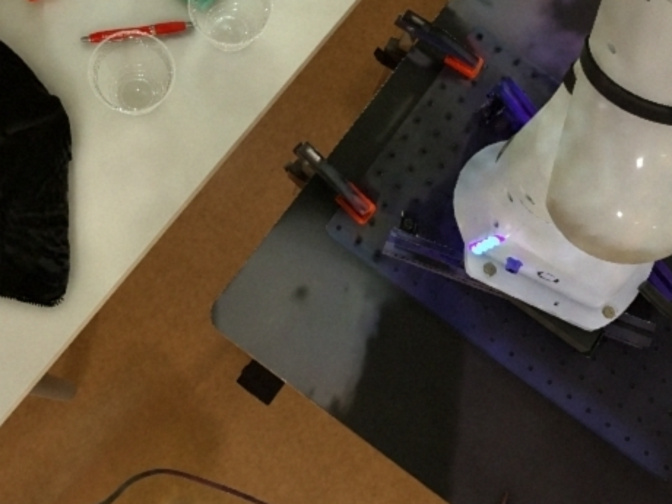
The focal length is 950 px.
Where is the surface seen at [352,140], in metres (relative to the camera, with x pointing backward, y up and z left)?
(-1.054, 0.123, -0.019)

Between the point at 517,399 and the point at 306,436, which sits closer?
the point at 517,399

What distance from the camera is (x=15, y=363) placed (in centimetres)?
103.8

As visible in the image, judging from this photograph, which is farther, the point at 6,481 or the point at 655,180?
the point at 6,481

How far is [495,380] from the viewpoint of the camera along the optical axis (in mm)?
1023

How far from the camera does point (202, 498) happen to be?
178.7cm

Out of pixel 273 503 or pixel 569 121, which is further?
pixel 273 503

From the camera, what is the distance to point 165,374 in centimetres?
182.1

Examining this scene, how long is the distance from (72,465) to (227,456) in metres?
0.290

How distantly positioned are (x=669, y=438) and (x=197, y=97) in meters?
0.655

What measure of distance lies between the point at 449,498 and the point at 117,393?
3.192ft

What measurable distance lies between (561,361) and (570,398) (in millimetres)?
40

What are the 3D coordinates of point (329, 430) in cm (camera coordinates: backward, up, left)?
(-183.8, -34.6, 1.3)

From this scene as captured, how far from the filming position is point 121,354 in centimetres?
181.8

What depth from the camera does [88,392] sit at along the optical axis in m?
1.798

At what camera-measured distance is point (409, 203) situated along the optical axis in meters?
1.035

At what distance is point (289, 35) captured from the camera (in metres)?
1.148
